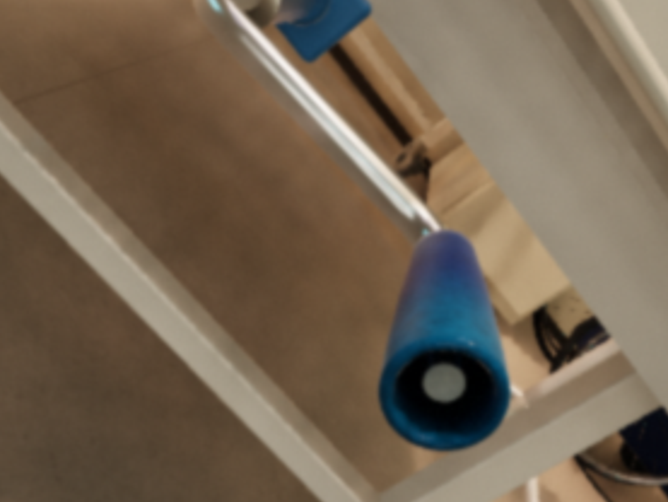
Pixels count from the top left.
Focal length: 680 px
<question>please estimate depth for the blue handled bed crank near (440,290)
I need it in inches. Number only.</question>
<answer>5.6</answer>
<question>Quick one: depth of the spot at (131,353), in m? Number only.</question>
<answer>0.738</answer>
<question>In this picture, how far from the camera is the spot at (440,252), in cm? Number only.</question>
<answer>16.7</answer>
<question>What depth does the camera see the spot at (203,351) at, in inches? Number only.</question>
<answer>20.8</answer>
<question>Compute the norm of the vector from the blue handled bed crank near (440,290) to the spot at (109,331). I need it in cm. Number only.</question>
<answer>64.4</answer>
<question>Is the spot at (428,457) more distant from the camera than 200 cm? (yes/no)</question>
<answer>no</answer>
